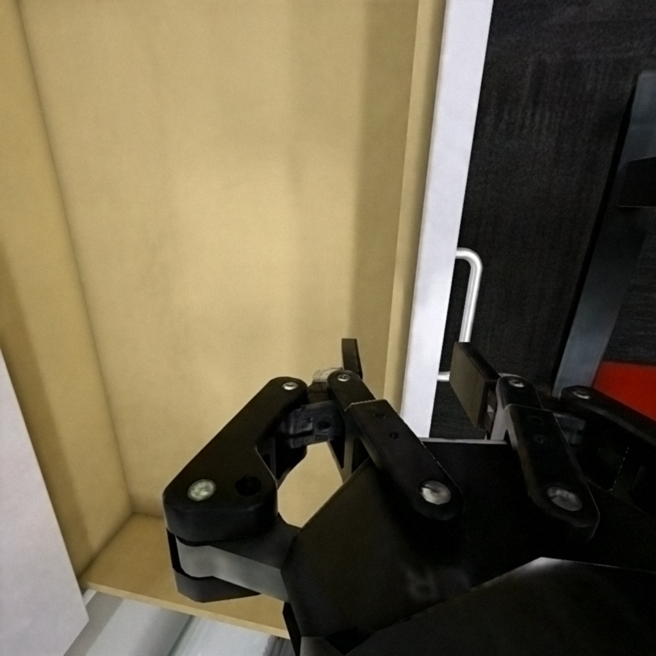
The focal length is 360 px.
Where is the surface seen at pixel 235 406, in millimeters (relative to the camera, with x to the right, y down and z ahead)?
(-104, 89, 402)

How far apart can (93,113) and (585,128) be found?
85.5 centimetres

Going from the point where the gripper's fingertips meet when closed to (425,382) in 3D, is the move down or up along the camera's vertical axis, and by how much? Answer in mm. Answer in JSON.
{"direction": "down", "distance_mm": 20}

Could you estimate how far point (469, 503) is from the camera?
0.250 ft

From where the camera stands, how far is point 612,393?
2.889ft

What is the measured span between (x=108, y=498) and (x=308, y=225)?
425 millimetres

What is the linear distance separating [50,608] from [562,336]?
956 mm

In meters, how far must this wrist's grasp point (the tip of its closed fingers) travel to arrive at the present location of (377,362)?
0.180

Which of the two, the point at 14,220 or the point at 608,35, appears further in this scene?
the point at 608,35

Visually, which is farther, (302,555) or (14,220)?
(14,220)

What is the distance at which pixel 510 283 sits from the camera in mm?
844

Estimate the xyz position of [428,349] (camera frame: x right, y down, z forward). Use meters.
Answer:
(0.061, 0.013, 0.216)

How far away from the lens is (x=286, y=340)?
36.1cm

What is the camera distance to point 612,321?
0.746 m

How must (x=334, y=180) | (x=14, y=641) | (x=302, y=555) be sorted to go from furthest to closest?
(x=14, y=641) → (x=334, y=180) → (x=302, y=555)

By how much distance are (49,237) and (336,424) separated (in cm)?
37.2

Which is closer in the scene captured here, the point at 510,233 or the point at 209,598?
the point at 209,598

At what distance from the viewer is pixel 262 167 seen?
0.307 m

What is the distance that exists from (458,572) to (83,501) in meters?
0.493

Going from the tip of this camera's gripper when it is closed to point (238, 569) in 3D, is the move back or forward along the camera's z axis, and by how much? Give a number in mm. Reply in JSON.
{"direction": "back", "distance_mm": 99}

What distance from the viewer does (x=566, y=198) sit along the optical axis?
0.763m

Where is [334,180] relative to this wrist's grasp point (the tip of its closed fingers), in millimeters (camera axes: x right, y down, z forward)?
(-30, -138, 128)

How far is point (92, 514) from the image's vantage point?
16.87 inches

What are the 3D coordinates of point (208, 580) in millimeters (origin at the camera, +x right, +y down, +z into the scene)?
(-26, 54, 77)

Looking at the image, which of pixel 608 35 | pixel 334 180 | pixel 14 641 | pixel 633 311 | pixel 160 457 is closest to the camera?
pixel 334 180

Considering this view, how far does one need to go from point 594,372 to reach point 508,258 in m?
0.314

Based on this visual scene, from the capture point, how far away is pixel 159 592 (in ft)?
1.318
